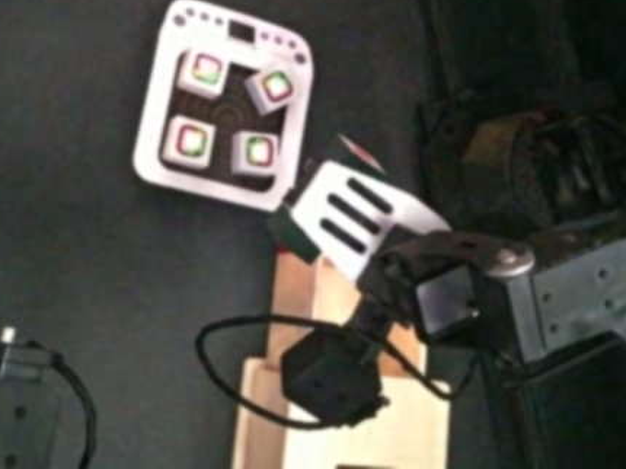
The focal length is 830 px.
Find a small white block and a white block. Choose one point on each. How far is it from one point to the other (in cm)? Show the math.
Small white block: pixel (203, 69), depth ≈ 73.6 cm
White block: pixel (245, 150), depth ≈ 73.7 cm
Offset in the image plane ≈ 8.2 cm
Depth offset = 73.7 − 73.6 = 0.1 cm
Straight-line distance = √(offset in the image plane² + depth offset²) = √(8.2² + 0.1²) = 8.2 cm
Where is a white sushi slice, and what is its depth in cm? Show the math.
Location: (281, 89)
Opposite edges: (251, 98), (291, 78)
Size in pixels = √((291 − 251)² + (98 − 78)²) = 45 px
Actual size ≈ 4.1 cm
Distance = focal length × actual size ÷ size in pixels = 830 × 4.1 ÷ 45 = 75.6 cm
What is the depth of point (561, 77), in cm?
95.9
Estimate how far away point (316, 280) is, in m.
0.694
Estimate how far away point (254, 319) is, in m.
0.488
